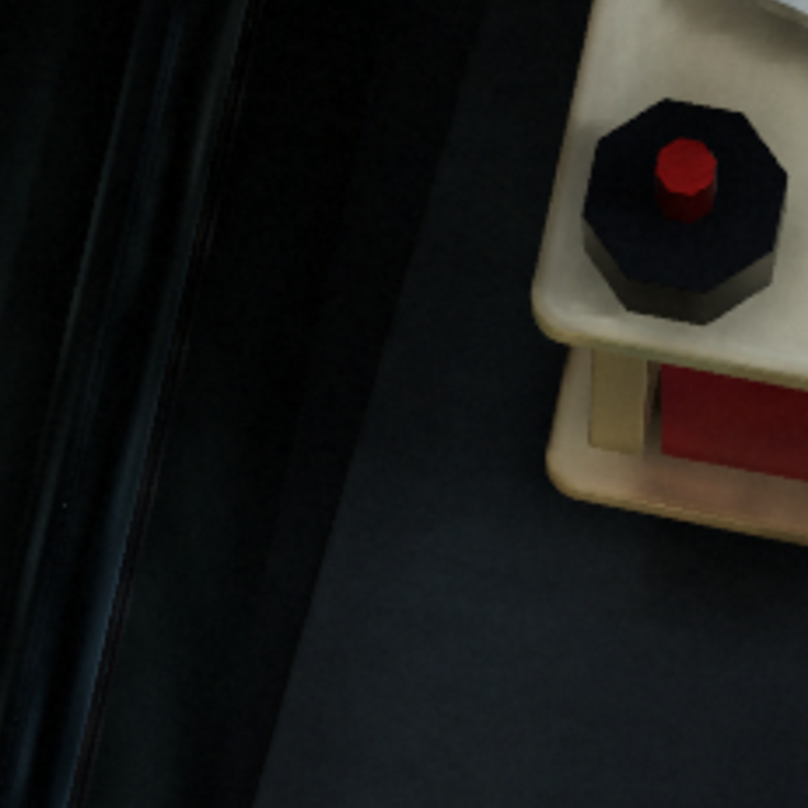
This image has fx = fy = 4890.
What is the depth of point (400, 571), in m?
0.878
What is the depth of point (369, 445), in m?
0.886
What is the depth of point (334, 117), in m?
0.910
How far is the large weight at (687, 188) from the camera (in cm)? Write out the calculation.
Physical span ≈ 3.4 cm
Opposite edges: (663, 317), (703, 105)
Span in pixels = √((703 − 663)² + (317 − 105)²) = 216 px
Distance = focal length × physical span / span in pixels = 4890 × 3.4 / 216 = 77.0 cm
